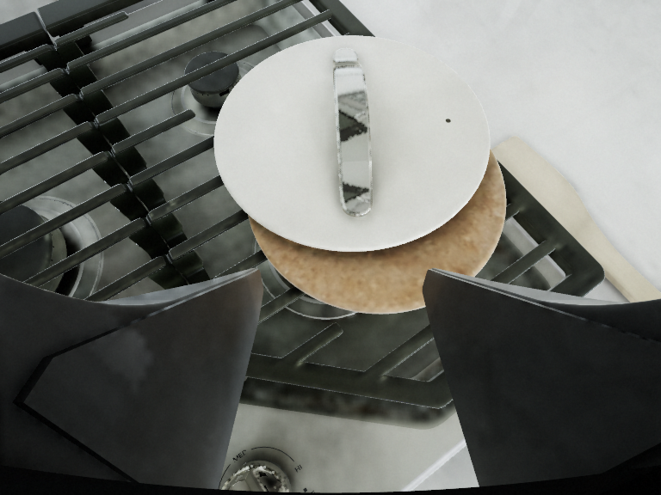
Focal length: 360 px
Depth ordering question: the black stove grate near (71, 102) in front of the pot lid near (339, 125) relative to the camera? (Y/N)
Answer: N
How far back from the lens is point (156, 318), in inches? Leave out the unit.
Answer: 2.2
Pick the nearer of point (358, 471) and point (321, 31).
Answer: point (358, 471)
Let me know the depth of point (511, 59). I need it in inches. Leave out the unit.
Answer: 14.7
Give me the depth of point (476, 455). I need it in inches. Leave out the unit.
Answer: 3.5
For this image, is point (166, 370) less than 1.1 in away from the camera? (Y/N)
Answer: N
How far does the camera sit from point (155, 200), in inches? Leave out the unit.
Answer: 11.4
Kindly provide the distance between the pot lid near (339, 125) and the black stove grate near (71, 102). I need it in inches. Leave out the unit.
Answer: 9.2
